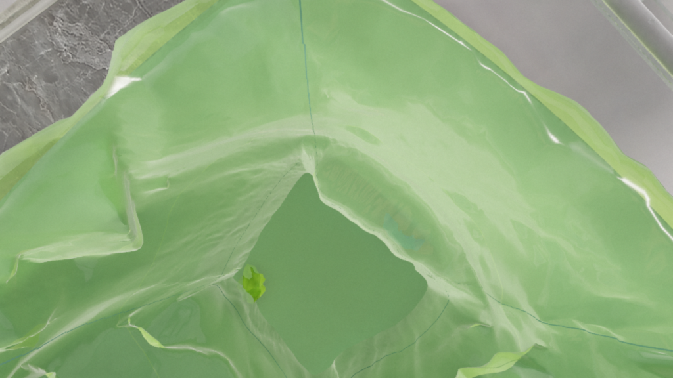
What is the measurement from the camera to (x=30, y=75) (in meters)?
0.374

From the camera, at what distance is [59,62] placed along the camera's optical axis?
1.235ft

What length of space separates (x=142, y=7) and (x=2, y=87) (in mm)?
152

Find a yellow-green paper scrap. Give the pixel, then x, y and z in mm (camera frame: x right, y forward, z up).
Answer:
[256, 287], at (-68, 337, -85)

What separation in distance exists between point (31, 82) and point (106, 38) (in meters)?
0.082

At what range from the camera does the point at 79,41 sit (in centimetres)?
37.9

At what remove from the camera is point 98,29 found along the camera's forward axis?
14.98 inches

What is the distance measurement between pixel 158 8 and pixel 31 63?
0.131 metres

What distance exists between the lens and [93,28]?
1.248ft

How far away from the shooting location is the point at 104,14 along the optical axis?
38.2 cm

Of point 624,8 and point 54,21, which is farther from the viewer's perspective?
point 54,21

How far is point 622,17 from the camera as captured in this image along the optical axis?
0.247 ft

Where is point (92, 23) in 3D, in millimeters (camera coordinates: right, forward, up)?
(-236, 381, 161)

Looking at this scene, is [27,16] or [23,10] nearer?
[27,16]

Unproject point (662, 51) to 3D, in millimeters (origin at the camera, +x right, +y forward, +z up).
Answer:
(61, 74, 26)

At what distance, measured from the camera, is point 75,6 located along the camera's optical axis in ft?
1.252

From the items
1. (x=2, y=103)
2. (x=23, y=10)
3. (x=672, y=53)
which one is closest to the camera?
(x=672, y=53)

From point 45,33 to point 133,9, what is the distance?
87 mm
